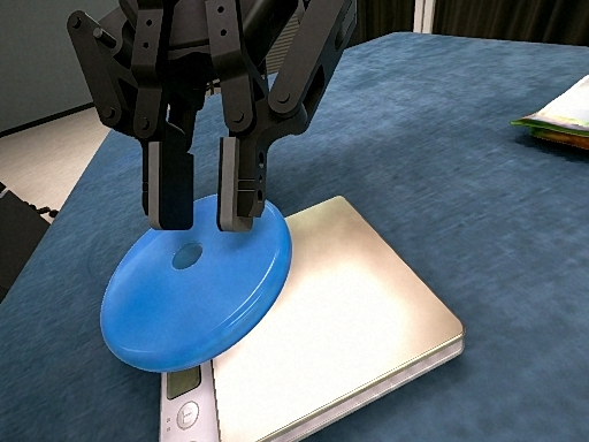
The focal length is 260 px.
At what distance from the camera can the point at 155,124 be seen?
107mm

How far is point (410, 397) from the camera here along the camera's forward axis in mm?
100

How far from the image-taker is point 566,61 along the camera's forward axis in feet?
0.911

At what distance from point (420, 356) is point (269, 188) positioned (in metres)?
0.167

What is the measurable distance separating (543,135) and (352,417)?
0.231 m

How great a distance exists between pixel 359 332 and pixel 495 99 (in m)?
0.280

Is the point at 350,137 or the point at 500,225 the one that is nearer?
the point at 500,225

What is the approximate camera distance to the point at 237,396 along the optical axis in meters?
0.096

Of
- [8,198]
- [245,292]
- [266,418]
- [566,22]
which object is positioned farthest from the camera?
[566,22]

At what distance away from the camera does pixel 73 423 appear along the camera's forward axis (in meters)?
0.120

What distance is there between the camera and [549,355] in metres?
0.100

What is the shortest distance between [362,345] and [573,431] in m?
0.070

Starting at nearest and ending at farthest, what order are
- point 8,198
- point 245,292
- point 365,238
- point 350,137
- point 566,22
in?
point 245,292
point 365,238
point 350,137
point 8,198
point 566,22

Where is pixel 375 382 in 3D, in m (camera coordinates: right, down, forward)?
(0.029, 0.057, 0.091)

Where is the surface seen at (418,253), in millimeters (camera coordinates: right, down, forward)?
(70, 19, 145)

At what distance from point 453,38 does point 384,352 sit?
0.536m

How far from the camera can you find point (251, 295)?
110 millimetres

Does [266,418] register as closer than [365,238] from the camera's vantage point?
Yes

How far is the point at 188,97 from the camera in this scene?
0.122m

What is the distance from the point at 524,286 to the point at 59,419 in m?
0.230

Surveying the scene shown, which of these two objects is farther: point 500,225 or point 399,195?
point 399,195

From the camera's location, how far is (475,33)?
528mm

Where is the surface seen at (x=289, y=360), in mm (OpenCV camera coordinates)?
(-2, 55, 101)
